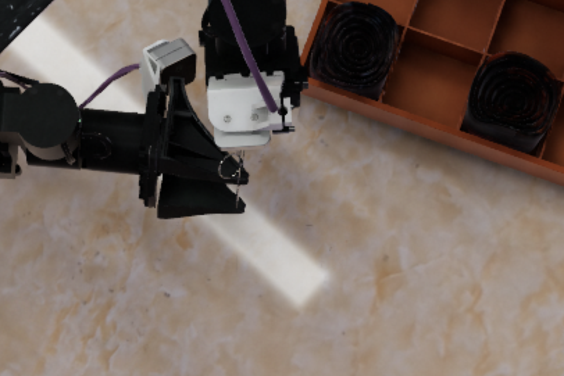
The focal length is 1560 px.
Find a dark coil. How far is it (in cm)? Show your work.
Position in the image: (527, 108)
Edges: (470, 84), (555, 114)
Size in pixels = √((555 - 470)² + (114 - 84)²) = 90 px
Actual size ≈ 8.8 cm
Depth = focal length × actual size / size in pixels = 1560 × 8.8 / 90 = 152.5 cm
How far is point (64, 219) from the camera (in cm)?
158.4
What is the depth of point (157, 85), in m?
1.428
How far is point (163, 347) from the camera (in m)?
1.557
